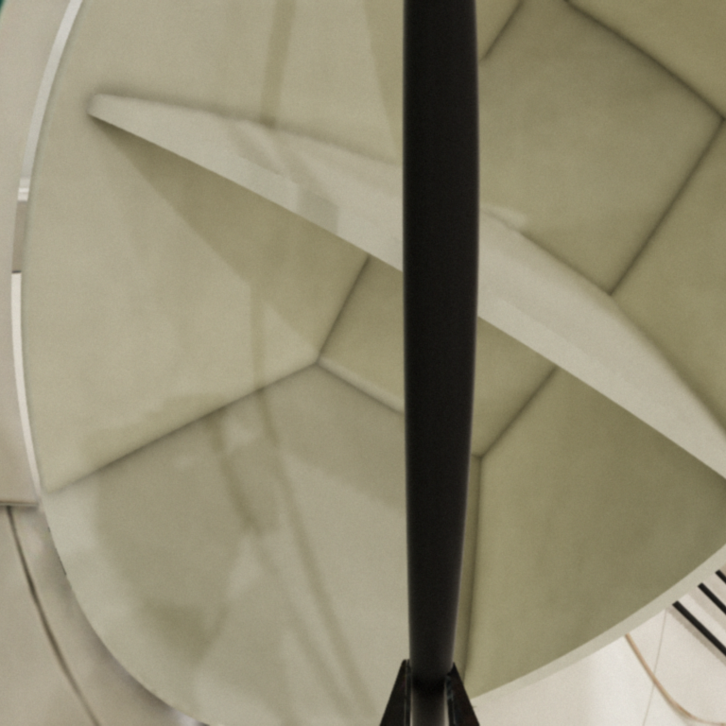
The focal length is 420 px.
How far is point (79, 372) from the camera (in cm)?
18.1
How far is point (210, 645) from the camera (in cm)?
19.0
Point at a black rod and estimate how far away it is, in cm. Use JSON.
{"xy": [426, 34], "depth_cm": 4.3}
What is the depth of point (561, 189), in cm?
36.3
